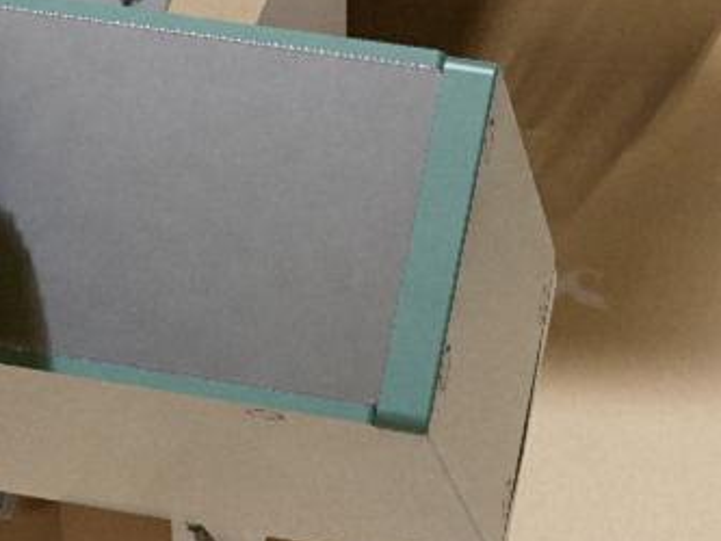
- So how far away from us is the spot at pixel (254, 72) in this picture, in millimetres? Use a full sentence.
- Looking through the camera, the spot at pixel (254, 72) is about 396 mm away.
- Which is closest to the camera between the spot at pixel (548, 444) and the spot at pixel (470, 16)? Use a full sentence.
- Between the spot at pixel (548, 444) and the spot at pixel (470, 16), the lens is nearest to the spot at pixel (548, 444).
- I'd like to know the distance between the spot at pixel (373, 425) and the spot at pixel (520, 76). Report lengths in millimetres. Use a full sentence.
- The direct distance between the spot at pixel (373, 425) and the spot at pixel (520, 76) works out to 365 mm.
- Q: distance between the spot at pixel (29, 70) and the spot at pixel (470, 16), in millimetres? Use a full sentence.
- The spot at pixel (29, 70) and the spot at pixel (470, 16) are 367 mm apart.
